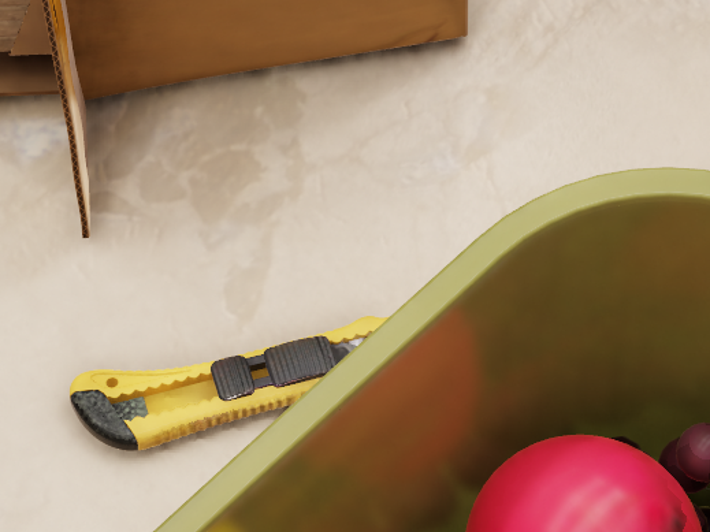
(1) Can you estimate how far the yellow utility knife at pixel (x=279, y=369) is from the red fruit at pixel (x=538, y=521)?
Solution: 14.1 centimeters
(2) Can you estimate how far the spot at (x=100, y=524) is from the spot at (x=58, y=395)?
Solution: 4.8 centimeters
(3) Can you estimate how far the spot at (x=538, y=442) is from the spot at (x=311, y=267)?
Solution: 14.2 centimeters
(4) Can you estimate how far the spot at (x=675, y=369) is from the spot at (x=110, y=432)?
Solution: 18.6 centimeters
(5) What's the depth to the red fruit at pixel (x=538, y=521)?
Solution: 108.0 centimeters
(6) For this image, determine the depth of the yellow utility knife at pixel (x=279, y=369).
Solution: 118.8 centimeters
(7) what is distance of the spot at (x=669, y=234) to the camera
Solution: 106.2 centimeters
